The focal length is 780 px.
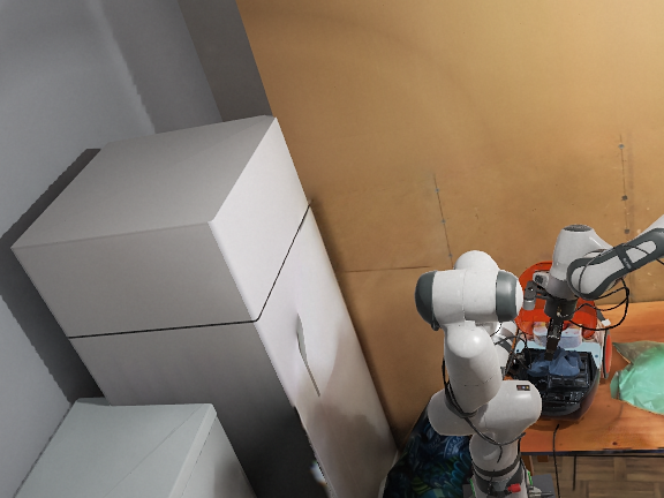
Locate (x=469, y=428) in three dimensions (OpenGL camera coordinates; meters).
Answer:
(0.306, -0.399, -1.716)

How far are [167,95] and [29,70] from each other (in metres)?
0.818

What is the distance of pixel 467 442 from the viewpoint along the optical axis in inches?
112.00

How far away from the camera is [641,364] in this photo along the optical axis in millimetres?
2157

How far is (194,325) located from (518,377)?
2.958 ft

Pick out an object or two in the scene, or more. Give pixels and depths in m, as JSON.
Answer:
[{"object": "blue cloth", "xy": [563, 364], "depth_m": 1.984}]

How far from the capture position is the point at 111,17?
2872 mm

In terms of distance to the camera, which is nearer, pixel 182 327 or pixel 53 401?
pixel 182 327

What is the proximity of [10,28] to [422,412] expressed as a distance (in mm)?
1870

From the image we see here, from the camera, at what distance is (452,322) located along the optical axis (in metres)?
1.554

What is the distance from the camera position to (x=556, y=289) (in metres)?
1.885

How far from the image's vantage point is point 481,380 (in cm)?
157.1

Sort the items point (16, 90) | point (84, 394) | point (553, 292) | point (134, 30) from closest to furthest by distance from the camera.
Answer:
point (553, 292) → point (16, 90) → point (84, 394) → point (134, 30)

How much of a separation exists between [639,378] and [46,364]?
5.682 feet

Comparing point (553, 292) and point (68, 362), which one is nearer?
point (553, 292)

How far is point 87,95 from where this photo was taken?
8.844ft

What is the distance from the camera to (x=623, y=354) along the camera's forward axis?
222.6 cm

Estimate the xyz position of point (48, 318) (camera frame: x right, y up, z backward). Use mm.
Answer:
(-859, -212, -2419)
